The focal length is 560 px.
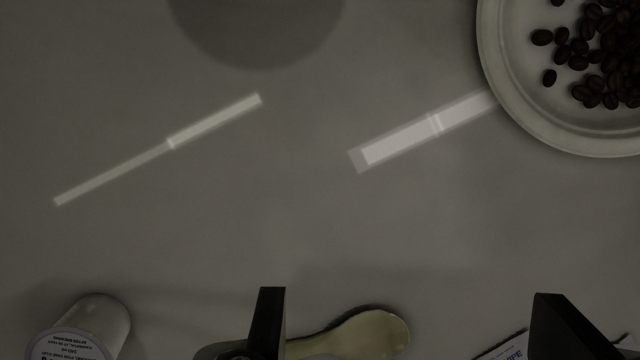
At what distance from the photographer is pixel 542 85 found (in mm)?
301

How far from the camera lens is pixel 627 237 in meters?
0.330

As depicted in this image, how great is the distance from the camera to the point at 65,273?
13.47 inches

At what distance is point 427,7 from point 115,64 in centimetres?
17.0

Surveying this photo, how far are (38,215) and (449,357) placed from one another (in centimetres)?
26.9

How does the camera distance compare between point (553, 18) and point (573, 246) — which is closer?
point (553, 18)

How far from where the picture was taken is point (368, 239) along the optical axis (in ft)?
1.090

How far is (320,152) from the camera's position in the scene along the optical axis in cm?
31.6

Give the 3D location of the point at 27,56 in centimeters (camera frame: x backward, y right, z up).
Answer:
(-30.1, -15.8, 6.7)

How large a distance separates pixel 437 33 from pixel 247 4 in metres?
0.101

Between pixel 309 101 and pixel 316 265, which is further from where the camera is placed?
pixel 316 265

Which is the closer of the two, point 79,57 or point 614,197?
point 79,57

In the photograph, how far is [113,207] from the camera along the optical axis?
1.077ft

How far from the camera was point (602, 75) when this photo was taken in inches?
11.76

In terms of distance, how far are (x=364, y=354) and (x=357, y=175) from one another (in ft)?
0.384

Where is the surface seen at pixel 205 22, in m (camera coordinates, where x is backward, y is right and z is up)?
(-0.294, -0.061, 0.083)

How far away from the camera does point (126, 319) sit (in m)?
0.343
